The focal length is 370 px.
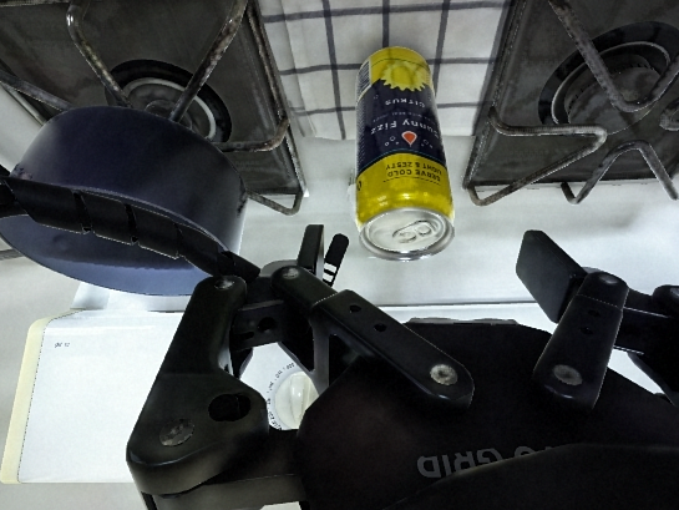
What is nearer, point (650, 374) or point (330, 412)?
point (330, 412)

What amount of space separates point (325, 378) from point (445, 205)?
12.5 centimetres

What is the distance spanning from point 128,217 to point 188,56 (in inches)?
9.32

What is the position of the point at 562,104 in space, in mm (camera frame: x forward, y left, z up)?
(319, -201, 135)

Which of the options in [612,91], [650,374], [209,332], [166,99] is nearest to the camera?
[209,332]

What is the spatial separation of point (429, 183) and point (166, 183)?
17.3 centimetres

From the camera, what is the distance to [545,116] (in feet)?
1.09

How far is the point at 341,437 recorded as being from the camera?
2.70 inches

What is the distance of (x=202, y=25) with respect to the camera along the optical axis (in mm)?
276

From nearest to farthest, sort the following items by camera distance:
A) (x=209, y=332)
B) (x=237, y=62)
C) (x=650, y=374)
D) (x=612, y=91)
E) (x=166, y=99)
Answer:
(x=209, y=332) < (x=650, y=374) < (x=612, y=91) < (x=237, y=62) < (x=166, y=99)

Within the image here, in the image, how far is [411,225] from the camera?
198 mm

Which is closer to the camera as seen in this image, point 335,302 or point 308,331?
point 335,302

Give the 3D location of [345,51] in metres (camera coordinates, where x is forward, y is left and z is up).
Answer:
(0.266, -0.005, 0.148)

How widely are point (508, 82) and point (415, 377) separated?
1.019 feet

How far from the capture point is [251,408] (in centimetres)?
7.2

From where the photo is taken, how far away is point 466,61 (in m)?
0.27

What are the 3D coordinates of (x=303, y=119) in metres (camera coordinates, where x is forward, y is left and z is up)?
(0.321, 0.031, 0.118)

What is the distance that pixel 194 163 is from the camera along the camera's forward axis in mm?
273

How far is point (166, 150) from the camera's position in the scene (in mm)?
262

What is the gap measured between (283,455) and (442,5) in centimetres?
26.9

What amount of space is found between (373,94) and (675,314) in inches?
7.64

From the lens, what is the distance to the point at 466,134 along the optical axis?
1.046 ft
